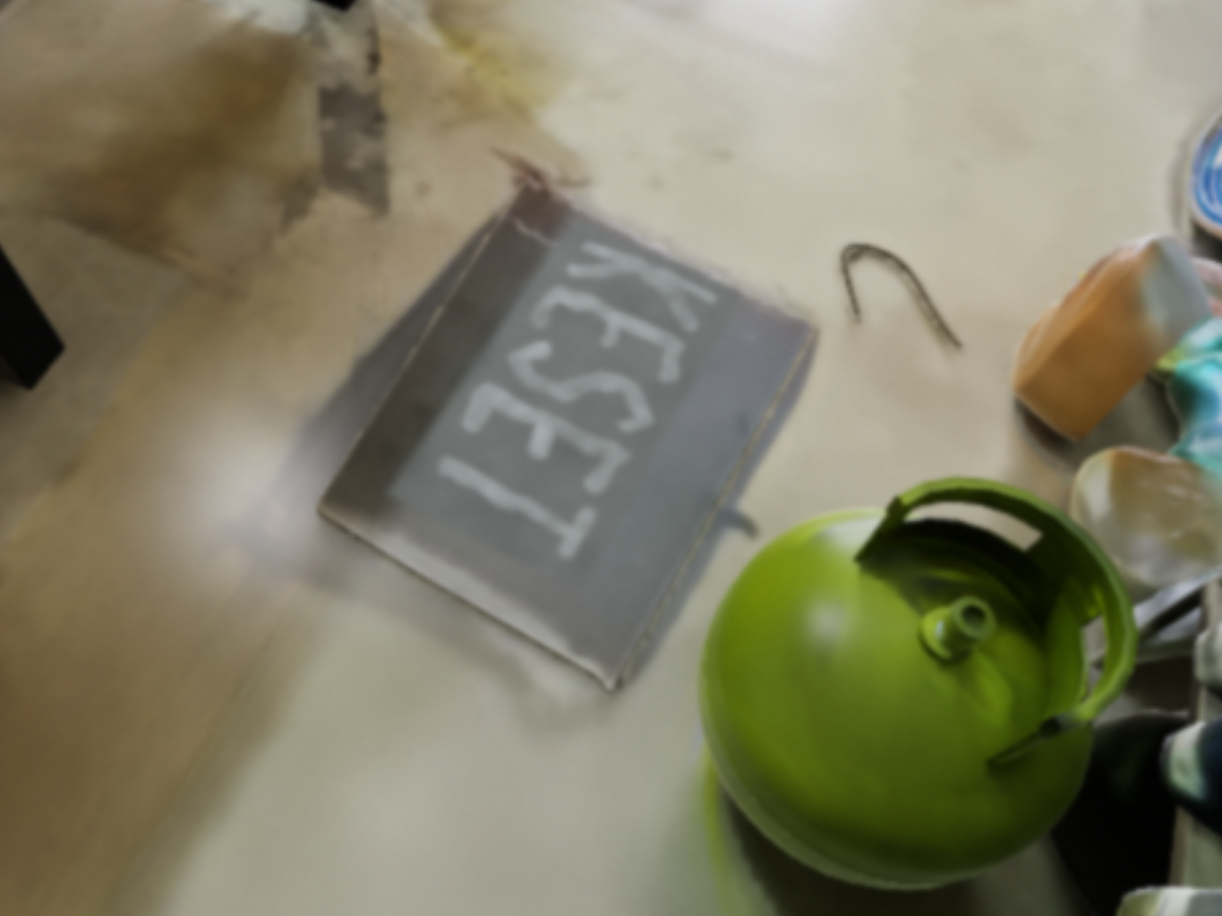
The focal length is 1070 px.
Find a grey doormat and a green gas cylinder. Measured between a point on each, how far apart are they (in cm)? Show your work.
Grey doormat: at (565, 329), depth ≈ 107.1 cm
Green gas cylinder: at (933, 740), depth ≈ 67.6 cm
Offset in the image plane ≈ 39.6 cm
Depth offset = 107.1 - 67.6 = 39.5 cm
Total distance = √(offset in the image plane² + depth offset²) = √(39.6² + 39.5²) = 55.9 cm
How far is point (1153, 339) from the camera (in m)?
0.915
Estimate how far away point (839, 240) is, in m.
1.177
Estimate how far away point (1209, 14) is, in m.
1.447
